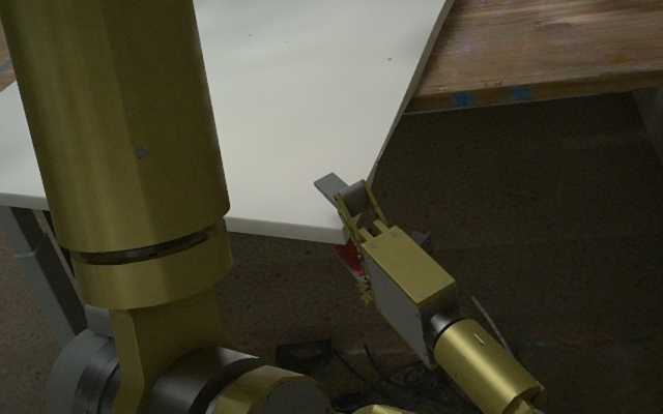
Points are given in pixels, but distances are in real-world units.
how far is it the spot at pixel 254,259 to the spot at pixel 115,35
=> 190.5 centimeters.
is the camera less than 300 centimeters away from the spot at pixel 254,259
=> Yes.
Which of the spot at pixel 507,33 and the spot at pixel 115,35 is at the greater distance from the camera?
=> The spot at pixel 507,33.
Let me know the depth of the spot at pixel 320,374.
=> 182.6 centimeters.
How much is the distance from the spot at pixel 593,297 to the spot at pixel 450,321?
=> 130.7 centimeters.
What's the z-distance of the spot at pixel 89,30 from the camera?
=> 31.5 centimeters.
In this picture, how far from the camera is the spot at pixel 593,297?
=> 187.2 centimeters.
